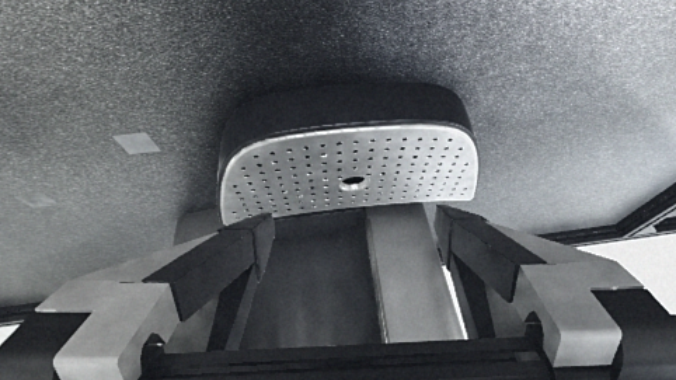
Operator: Aligning with the point at [296, 59]. Lateral correction? Vertical correction?
Robot: left: 0.028m; up: 0.057m
Operator: The point at [296, 59]: still ahead of the fingertips after they advance 0.03m in the direction they face? Reply YES or NO.
Robot: YES
